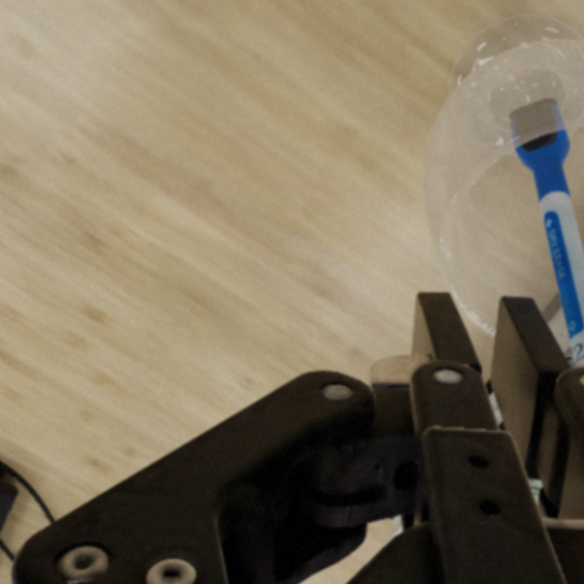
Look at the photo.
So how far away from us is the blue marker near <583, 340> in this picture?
Approx. 22.6 cm
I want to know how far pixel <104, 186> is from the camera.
Approx. 38.3 cm
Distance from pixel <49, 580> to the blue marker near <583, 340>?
Approx. 18.0 cm
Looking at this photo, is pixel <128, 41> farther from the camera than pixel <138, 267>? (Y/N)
N
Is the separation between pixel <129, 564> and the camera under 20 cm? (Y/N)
Y
